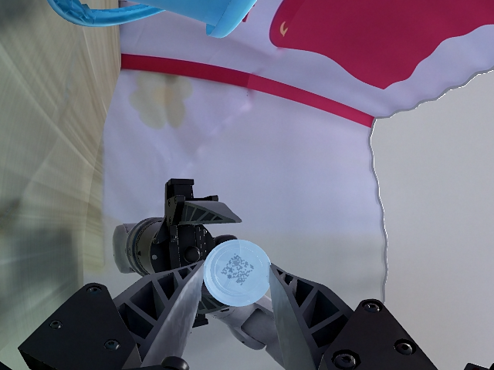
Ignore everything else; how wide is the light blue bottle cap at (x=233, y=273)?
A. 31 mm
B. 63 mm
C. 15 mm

A

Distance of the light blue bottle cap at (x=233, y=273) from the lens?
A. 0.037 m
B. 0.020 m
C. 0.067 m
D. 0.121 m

D

